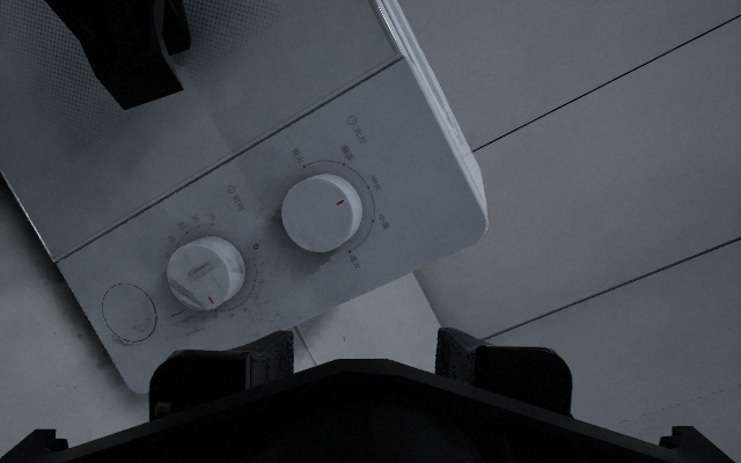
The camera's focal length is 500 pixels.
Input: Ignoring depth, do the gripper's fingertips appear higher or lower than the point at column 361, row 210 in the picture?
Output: Lower
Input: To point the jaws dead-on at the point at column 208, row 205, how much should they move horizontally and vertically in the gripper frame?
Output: Left by 86 millimeters; up by 52 millimeters
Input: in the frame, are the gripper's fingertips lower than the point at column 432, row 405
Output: No
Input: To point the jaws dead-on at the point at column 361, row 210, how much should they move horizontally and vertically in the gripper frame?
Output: Left by 3 millimeters; up by 52 millimeters
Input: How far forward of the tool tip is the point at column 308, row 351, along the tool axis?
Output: 347 millimeters
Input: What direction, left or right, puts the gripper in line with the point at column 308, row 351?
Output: Left
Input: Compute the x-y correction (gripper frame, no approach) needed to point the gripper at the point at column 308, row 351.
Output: Left by 68 millimeters; down by 136 millimeters
